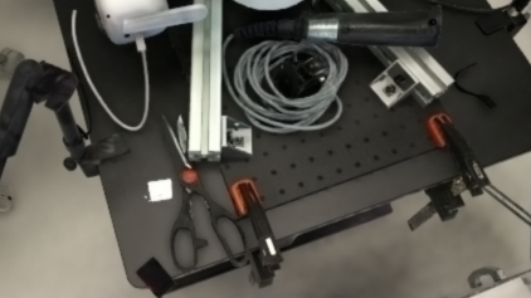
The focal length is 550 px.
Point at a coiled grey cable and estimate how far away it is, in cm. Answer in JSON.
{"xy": [334, 52], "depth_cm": 70.6}
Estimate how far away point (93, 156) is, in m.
0.68
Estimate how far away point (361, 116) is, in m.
0.70
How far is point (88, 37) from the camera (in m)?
0.76
